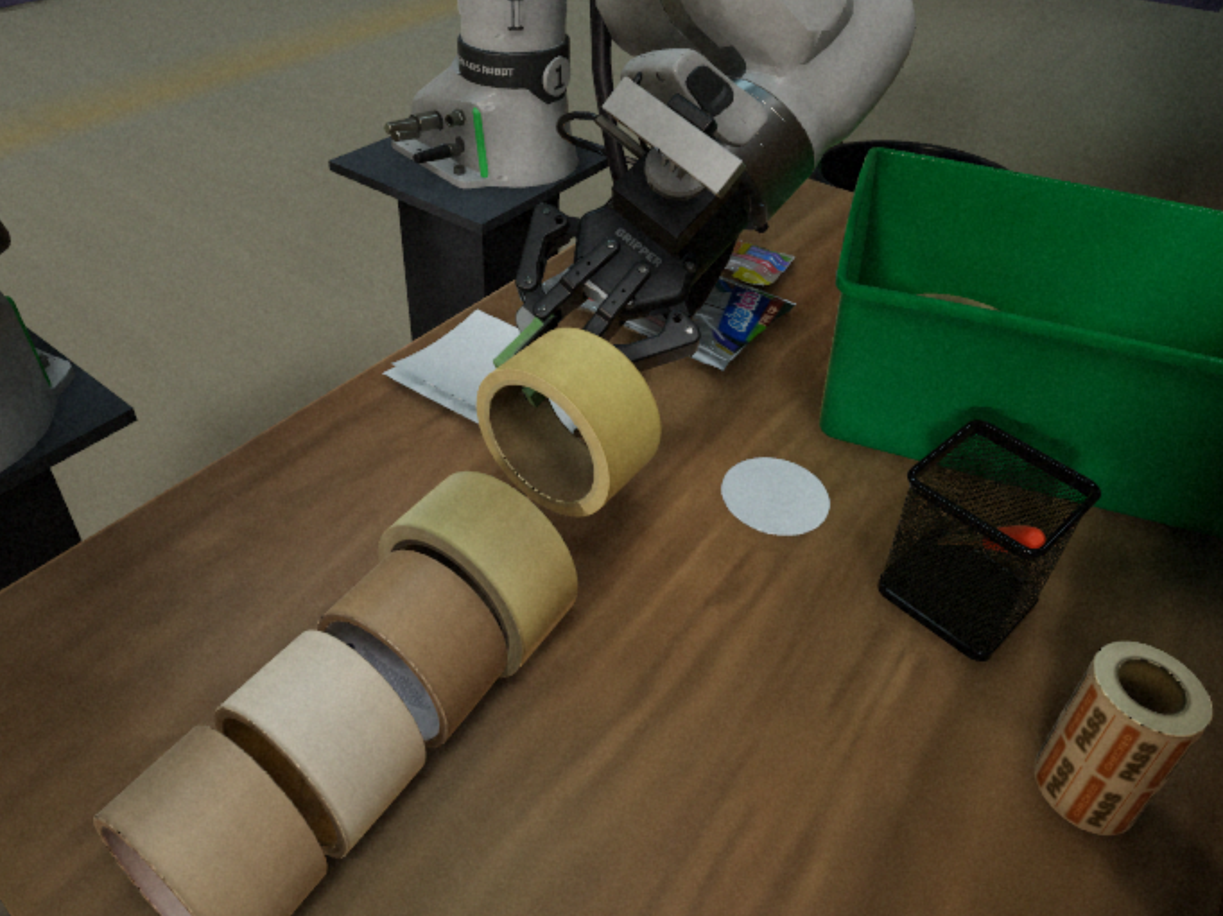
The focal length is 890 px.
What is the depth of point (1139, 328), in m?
0.720
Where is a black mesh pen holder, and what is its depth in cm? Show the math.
Position in the image: (936, 613)
Opposite edges: (921, 623), (1028, 444)
Span in pixels = sqrt((1028 - 921)**2 + (623 - 444)**2) = 209 px
True span ~ 12.1 cm
Depth = focal length * true span / span in pixels = 890 * 12.1 / 209 = 51.5 cm
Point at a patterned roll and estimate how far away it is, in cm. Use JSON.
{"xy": [1112, 710], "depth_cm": 39.2}
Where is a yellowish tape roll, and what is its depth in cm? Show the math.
Position in the image: (580, 357)
Opposite edges: (511, 357), (628, 482)
Span in pixels = sqrt((628 - 511)**2 + (482 - 357)**2) = 171 px
True span ~ 9.4 cm
Depth = focal length * true span / span in pixels = 890 * 9.4 / 171 = 48.9 cm
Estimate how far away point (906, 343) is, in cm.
58.4
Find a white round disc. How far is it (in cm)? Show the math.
Position in the image: (789, 493)
Opposite edges: (722, 478), (828, 514)
Span in pixels = sqrt((828 - 722)**2 + (514 - 478)**2) = 112 px
True span ~ 7.3 cm
Depth = focal length * true span / span in pixels = 890 * 7.3 / 112 = 58.0 cm
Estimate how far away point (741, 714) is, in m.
0.476
